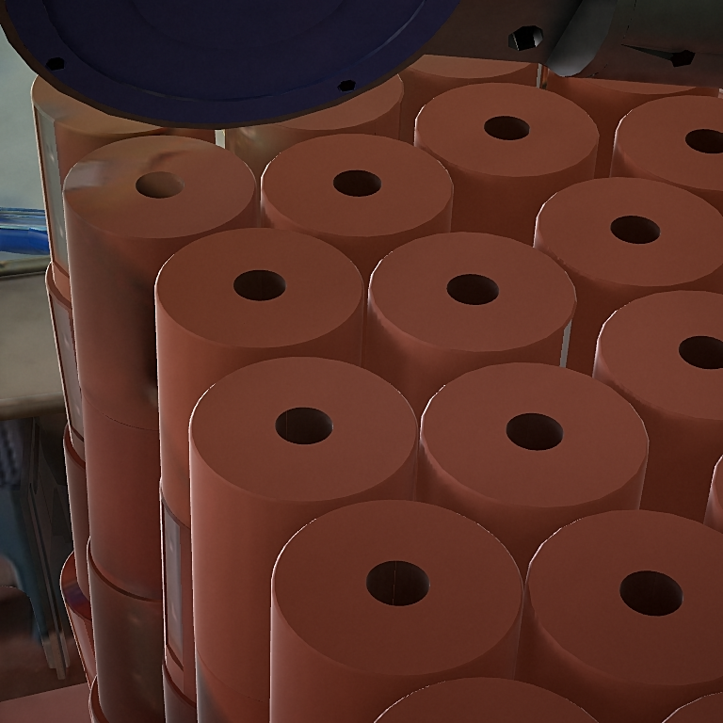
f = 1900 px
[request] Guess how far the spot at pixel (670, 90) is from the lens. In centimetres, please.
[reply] It's about 84.2 centimetres away.
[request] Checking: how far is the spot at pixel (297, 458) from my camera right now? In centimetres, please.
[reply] 64.0 centimetres from the camera.
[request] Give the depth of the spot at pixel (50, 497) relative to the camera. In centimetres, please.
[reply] It's about 183.2 centimetres away.
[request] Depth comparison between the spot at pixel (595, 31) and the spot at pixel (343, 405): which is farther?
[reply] It would be the spot at pixel (343, 405).
